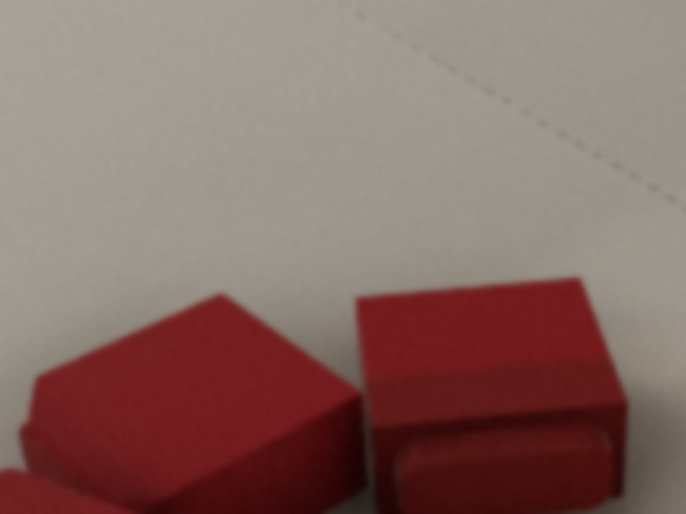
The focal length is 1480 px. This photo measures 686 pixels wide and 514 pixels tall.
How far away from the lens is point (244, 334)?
198 millimetres

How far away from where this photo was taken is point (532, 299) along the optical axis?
200mm

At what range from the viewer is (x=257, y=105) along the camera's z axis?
0.962ft

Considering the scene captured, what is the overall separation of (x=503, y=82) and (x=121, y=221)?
0.09 metres

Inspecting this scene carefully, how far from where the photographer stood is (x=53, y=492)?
148mm

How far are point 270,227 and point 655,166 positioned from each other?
0.229 ft

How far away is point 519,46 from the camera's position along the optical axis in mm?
310

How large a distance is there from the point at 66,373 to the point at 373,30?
0.15 metres

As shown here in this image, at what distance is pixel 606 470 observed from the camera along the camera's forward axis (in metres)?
0.18

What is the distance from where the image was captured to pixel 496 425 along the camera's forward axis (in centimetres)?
18.0

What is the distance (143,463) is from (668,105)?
0.483ft

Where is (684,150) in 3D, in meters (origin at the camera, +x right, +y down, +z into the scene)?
(0.062, -0.020, 0.267)

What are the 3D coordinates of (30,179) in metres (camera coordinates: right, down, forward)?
(-0.056, -0.014, 0.272)

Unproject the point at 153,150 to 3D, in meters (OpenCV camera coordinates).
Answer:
(-0.035, -0.020, 0.279)

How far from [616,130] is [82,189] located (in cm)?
9.8

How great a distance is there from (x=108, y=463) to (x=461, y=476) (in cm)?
4.2

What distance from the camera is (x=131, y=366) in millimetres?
193

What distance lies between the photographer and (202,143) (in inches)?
11.03
